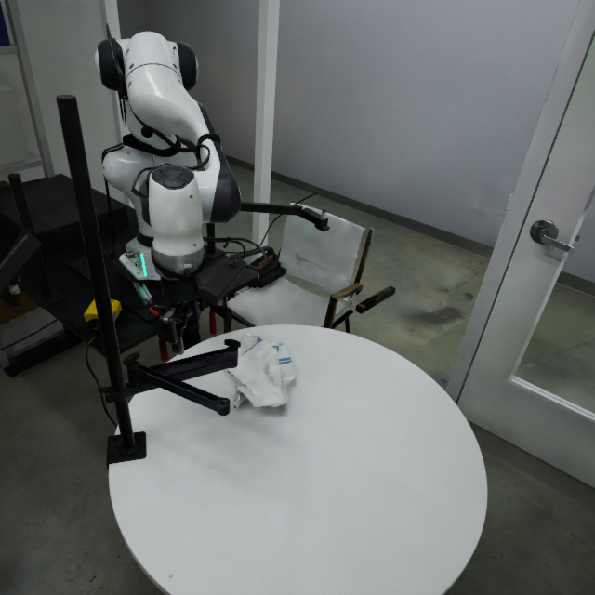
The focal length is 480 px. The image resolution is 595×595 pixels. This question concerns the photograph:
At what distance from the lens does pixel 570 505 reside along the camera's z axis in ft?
6.239

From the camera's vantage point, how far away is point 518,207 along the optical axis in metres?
1.711

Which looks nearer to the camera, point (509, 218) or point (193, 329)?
point (193, 329)

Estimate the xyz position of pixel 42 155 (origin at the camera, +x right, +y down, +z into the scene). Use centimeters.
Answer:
(-105.4, -58.6, 197.8)

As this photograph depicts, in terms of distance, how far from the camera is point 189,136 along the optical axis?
95.0 centimetres

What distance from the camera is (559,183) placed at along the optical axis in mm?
1598

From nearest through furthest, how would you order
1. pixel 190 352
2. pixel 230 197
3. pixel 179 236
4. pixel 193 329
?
pixel 179 236 → pixel 230 197 → pixel 193 329 → pixel 190 352

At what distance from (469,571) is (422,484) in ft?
2.679

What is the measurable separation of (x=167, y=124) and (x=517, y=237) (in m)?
1.347

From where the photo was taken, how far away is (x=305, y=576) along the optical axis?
2.981ft

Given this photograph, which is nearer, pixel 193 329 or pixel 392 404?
pixel 193 329

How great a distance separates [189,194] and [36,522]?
1.498 meters

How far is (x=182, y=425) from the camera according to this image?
1.186m

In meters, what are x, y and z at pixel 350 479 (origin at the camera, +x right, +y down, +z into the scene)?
(0.120, 0.415, 1.095)

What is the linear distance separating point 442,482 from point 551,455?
1220 millimetres

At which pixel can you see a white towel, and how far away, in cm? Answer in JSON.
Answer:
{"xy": [256, 376], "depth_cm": 128.2}

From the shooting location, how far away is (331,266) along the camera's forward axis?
220.8 centimetres

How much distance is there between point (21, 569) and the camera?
60.54 inches
